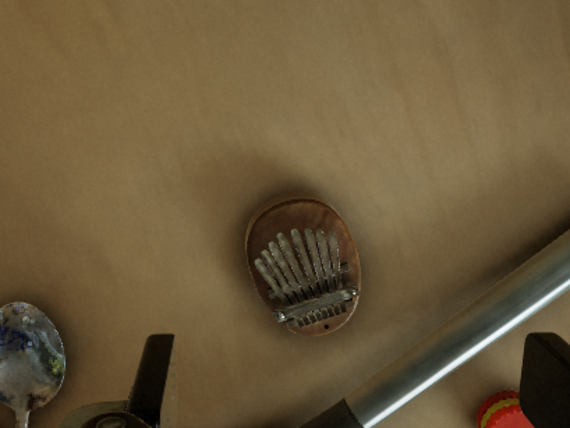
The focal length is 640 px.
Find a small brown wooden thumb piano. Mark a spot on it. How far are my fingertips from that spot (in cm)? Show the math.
Where the fingertips would meet: at (342, 345), depth ~ 16.9 cm
Small brown wooden thumb piano: at (312, 301), depth ~ 30.0 cm
Ahead = object depth - fingertip depth = 30.0 - 16.9 = 13.1 cm
Right of the fingertips ~ 0.5 cm
Down from the fingertips ~ 0.7 cm
Straight-line distance = sqrt(ahead**2 + right**2 + down**2) = sqrt(13.1**2 + 0.5**2 + 0.7**2) = 13.1 cm
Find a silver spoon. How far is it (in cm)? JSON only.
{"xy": [20, 363], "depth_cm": 32.3}
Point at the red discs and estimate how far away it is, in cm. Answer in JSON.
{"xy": [513, 393], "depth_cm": 33.3}
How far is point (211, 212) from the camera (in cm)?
31.0
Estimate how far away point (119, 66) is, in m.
0.293
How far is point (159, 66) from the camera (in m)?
0.293
